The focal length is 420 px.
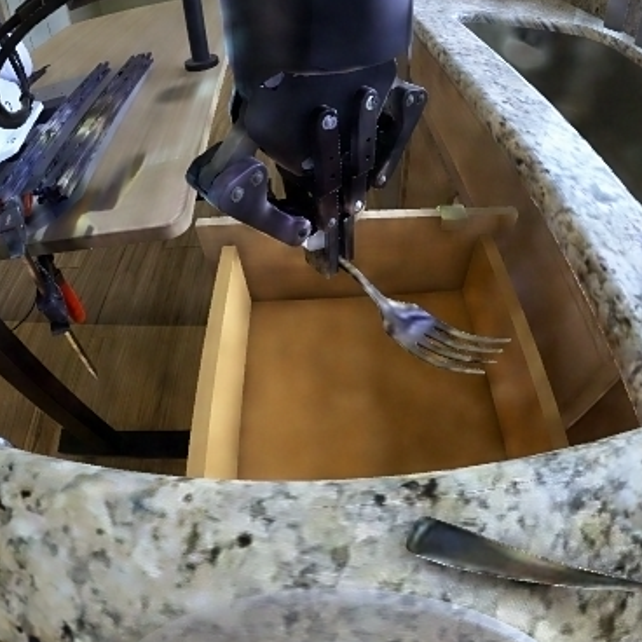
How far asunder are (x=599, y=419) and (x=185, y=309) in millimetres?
1316

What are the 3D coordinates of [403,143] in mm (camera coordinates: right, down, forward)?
(43, -91, 198)

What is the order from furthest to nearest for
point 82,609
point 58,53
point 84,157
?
point 58,53
point 84,157
point 82,609

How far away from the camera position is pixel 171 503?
174 mm

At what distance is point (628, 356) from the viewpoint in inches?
8.15

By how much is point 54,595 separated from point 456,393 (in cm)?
34.8

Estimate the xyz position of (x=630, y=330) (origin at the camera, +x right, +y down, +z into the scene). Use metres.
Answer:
(0.191, 0.015, 0.210)

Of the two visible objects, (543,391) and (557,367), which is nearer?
(543,391)

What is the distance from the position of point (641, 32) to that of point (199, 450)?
110.5cm

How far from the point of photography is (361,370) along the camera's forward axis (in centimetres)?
39.8

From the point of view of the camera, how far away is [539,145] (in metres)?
0.329

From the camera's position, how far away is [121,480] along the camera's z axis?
0.181 m

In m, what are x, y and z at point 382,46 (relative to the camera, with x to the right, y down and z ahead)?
(0.020, -0.089, 0.114)

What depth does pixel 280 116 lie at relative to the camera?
13.7 centimetres

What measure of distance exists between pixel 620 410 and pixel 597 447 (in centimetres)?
13.4

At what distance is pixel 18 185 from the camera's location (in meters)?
0.379

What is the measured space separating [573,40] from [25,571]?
121.1 centimetres

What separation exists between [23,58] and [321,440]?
0.617 metres

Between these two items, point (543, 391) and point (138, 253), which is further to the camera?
point (138, 253)

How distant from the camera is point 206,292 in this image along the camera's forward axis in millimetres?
1446

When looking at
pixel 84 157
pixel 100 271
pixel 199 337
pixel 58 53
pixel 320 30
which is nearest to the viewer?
pixel 320 30

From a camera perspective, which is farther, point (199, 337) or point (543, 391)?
point (199, 337)

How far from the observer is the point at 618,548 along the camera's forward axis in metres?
0.141
